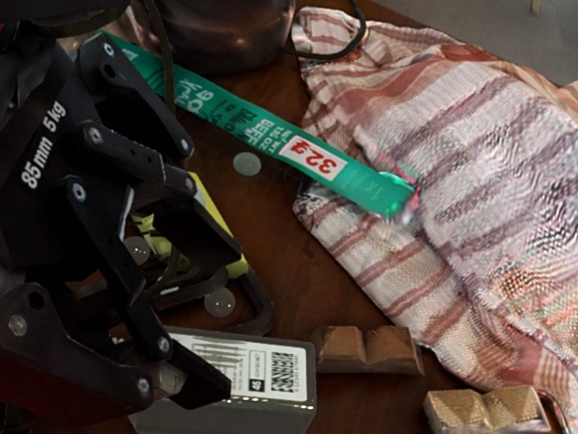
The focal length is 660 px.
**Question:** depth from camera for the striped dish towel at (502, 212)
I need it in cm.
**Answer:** Maybe 43.3 cm.

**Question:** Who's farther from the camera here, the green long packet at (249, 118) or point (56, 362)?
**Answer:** The green long packet at (249, 118) is further.

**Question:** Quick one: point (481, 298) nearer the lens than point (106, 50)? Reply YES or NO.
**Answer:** NO

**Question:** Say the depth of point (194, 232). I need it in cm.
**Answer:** The camera is 28.8 cm from point (194, 232).

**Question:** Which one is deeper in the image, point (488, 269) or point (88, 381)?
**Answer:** I think point (488, 269).

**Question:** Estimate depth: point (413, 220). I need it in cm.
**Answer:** Its depth is about 46.1 cm.

